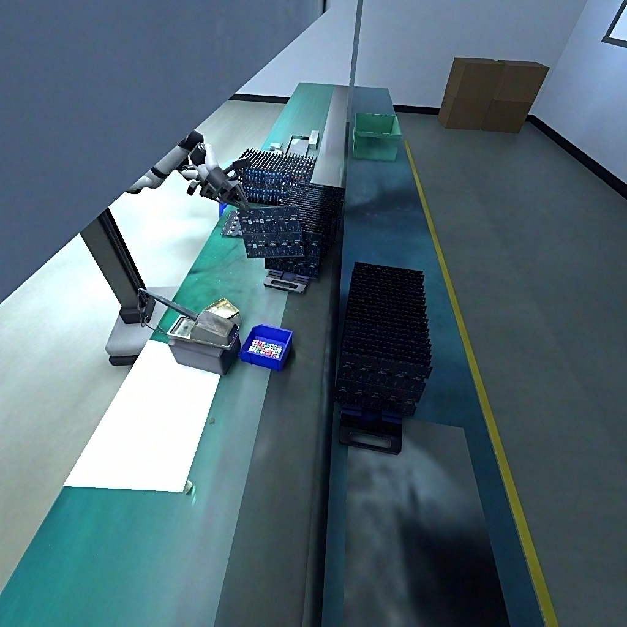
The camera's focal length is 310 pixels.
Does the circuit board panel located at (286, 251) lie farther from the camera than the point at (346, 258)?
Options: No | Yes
No
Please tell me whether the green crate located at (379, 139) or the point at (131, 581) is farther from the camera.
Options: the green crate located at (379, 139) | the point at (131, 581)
the green crate located at (379, 139)
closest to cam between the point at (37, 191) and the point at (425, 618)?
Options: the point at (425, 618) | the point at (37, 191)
the point at (37, 191)
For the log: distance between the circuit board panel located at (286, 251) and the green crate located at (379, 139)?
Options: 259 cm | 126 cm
126 cm
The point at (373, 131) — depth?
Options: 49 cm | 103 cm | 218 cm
218 cm
